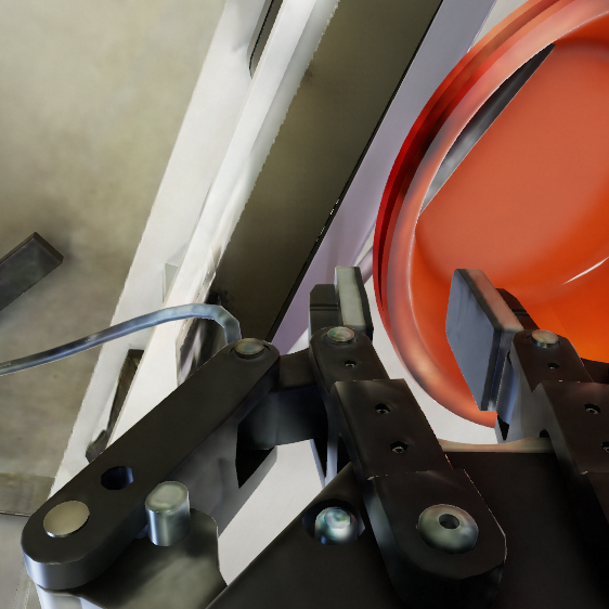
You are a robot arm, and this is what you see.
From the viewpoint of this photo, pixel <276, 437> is one hundred twenty millimetres away.
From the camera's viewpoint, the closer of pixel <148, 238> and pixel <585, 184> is pixel <585, 184>.
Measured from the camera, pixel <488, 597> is sixty-seven millimetres away.
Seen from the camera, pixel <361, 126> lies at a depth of three hundred ninety-four millimetres.
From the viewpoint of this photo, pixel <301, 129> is five hundred two millimetres away.
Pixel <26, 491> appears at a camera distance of one thousand four hundred twenty-five millimetres.
